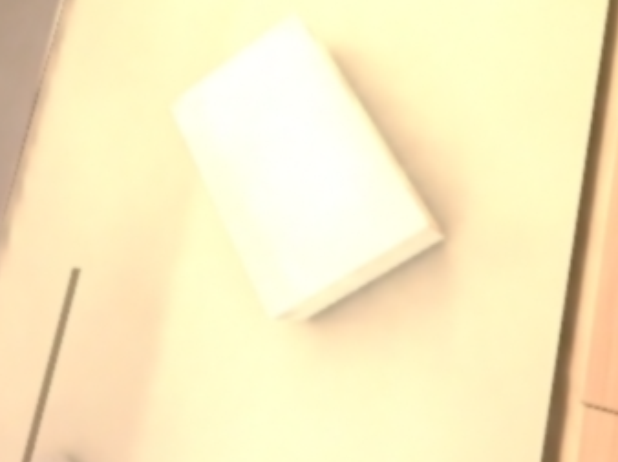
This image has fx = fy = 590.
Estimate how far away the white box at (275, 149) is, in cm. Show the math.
Real span ≈ 25.3 cm
Edge pixels: (223, 65), (361, 284)
Span in the image = √((361 − 223)² + (284 − 65)²) = 259 px
Depth = focal length × real span ÷ span in the image = 590 × 25.3 ÷ 259 = 57.6 cm
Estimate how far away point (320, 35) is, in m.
0.655
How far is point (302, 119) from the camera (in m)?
0.544
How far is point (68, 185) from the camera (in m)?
0.755
